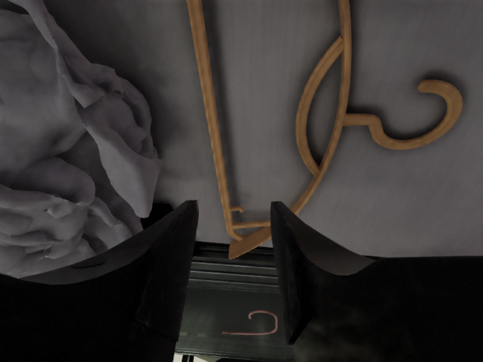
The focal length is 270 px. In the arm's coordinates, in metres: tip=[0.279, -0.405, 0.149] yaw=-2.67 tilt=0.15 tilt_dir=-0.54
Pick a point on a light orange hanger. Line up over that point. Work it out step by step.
Light orange hanger: pixel (453, 103)
Going straight down, the gripper lands at: (246, 89)
Gap right in the picture ≈ 0.157 m
Gap up in the picture ≈ -0.004 m
Picture right, in the arm's axes = (cos(yaw), sin(yaw)) = (cos(-2.67), sin(-2.67)) = (-0.891, -0.454)
Picture up, in the arm's axes = (-sin(yaw), cos(yaw)) = (0.454, -0.891)
Move = gap right · picture right + gap up · picture up = 0.157 · (-0.891, -0.454) + (-0.004) · (0.454, -0.891) = (-0.142, -0.068) m
Target = tip + move = (0.279, -0.405) + (-0.142, -0.068) = (0.137, -0.473) m
Distance to move = √((-0.142)² + (-0.068)²) = 0.157 m
Lined up before the move (within 0.02 m)? 0.157 ≥ 0.02, so no
